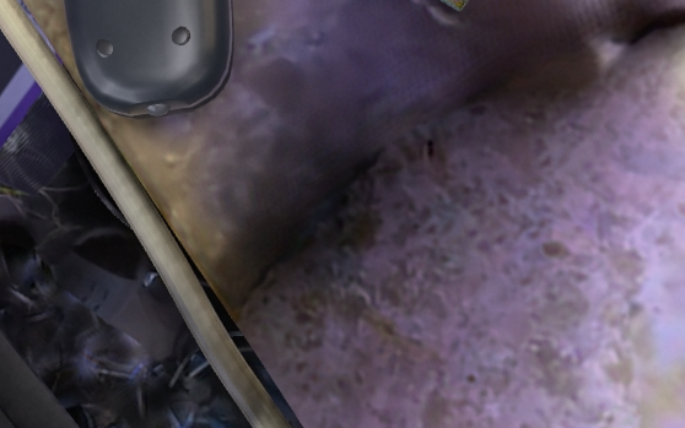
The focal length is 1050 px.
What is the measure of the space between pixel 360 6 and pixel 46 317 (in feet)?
3.812

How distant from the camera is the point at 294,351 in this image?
0.216m

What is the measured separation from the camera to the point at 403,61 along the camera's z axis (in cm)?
22.4

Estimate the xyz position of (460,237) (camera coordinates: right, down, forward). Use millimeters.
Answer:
(24, 5, 217)

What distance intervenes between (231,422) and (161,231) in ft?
3.520

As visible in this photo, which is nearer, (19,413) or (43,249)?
(19,413)

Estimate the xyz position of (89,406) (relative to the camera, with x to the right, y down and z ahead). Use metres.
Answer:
(-0.309, 0.235, 1.264)

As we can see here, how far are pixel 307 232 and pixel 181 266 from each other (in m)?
0.035

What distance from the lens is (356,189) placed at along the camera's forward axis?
0.220 metres

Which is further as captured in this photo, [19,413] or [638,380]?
[19,413]

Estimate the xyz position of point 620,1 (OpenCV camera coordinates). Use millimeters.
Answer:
(58, -45, 223)

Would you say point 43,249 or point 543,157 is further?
point 43,249

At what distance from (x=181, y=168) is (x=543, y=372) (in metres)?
0.086

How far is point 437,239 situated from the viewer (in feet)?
0.714

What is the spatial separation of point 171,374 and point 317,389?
1105mm

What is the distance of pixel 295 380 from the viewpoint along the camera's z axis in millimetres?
215

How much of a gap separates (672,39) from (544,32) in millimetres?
26

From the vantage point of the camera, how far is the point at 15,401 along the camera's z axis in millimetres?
1149

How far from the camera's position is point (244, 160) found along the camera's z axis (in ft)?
0.730

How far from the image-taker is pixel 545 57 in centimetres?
22.2

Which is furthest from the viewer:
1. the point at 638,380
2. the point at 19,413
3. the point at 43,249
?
the point at 43,249

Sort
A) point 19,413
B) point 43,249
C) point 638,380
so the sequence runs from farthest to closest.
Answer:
point 43,249 → point 19,413 → point 638,380

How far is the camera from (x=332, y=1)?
0.227 meters
